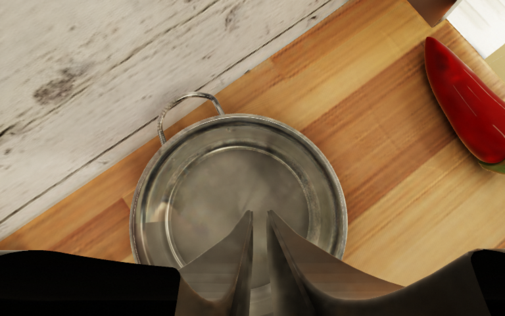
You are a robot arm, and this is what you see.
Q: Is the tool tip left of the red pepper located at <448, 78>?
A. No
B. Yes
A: B
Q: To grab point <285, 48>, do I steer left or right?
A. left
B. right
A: B
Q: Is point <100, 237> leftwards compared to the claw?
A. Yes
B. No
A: A
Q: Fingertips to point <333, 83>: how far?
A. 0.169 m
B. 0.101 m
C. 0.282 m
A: B
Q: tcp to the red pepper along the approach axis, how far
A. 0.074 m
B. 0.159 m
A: A
